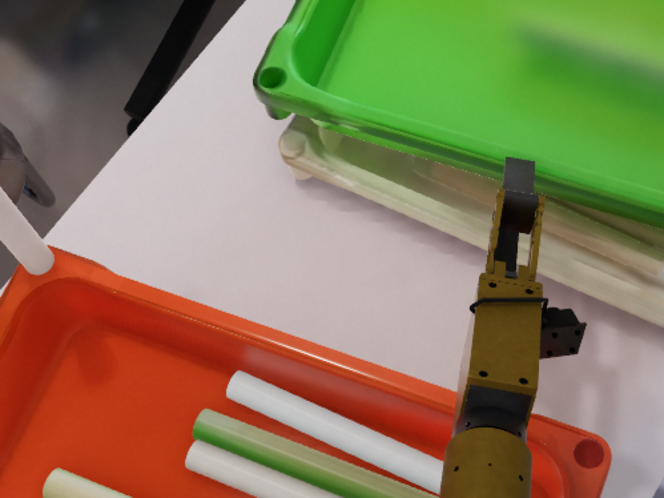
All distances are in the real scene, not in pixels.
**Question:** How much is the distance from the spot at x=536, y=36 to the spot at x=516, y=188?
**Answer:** 25.1 centimetres.

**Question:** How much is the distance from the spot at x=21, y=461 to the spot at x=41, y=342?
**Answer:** 8.9 centimetres.

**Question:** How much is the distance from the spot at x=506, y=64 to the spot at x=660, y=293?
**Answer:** 23.5 centimetres.

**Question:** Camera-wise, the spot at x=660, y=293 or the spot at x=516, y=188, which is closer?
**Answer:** The spot at x=516, y=188.

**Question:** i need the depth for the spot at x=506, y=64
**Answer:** 100.4 centimetres.

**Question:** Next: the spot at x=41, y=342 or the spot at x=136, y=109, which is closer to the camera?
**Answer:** The spot at x=41, y=342.

